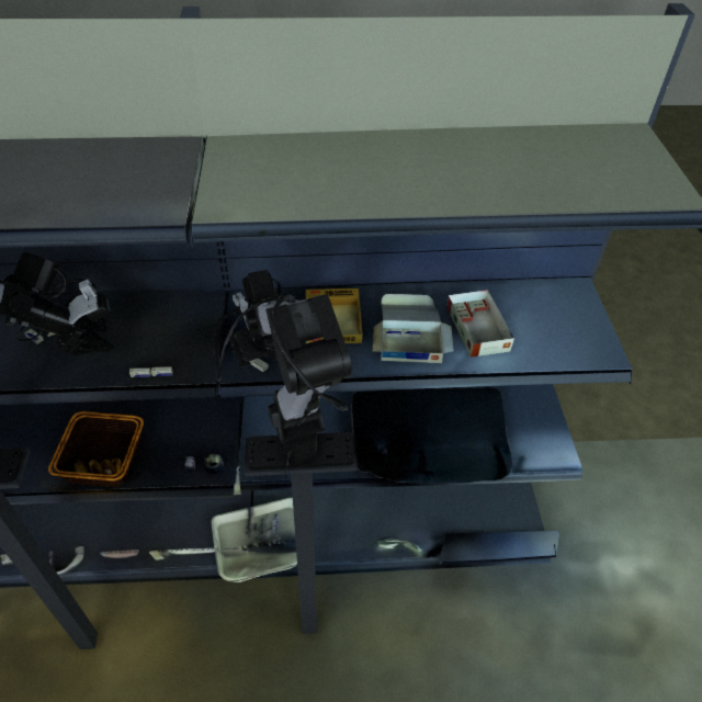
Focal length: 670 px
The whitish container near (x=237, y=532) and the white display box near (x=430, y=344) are 0.9 metres apart.
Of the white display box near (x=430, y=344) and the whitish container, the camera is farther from the whitish container.
